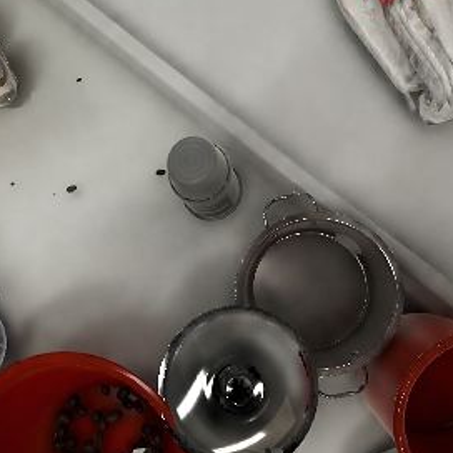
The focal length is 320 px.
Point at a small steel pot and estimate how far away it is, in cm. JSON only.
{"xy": [370, 305], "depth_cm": 22.1}
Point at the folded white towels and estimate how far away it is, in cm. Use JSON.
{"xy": [388, 4], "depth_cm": 20.0}
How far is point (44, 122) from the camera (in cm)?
26.2
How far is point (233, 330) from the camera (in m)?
0.188
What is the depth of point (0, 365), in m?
0.259
